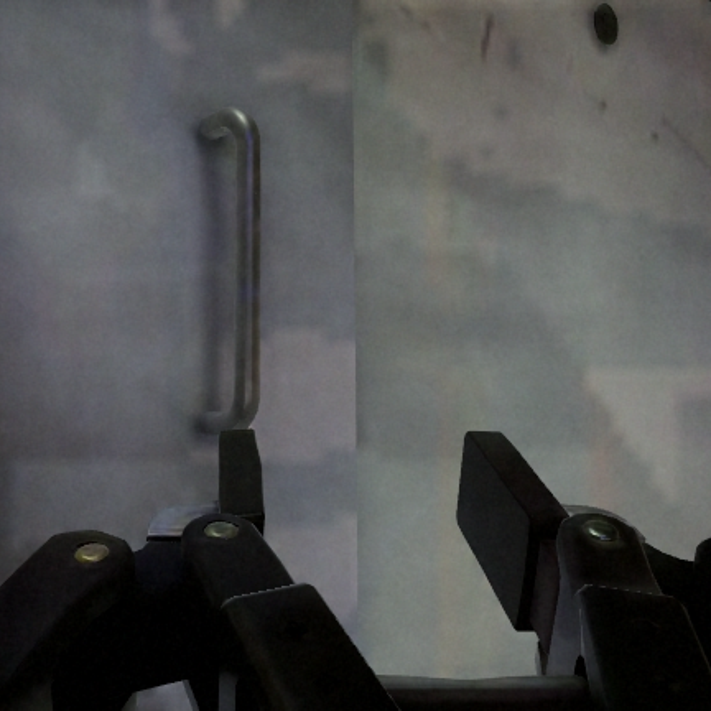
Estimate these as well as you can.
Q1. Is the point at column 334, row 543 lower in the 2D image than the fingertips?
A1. Yes.

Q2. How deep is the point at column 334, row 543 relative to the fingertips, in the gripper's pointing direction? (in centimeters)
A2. 12.9 cm more.

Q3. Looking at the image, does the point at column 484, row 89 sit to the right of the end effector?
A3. Yes

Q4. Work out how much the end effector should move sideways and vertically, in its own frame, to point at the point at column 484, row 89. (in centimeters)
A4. Move 10.2 cm right and 7.1 cm up.

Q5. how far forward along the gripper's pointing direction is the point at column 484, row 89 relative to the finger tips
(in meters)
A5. 0.259 m or so.

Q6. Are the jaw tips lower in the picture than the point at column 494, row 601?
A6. No.

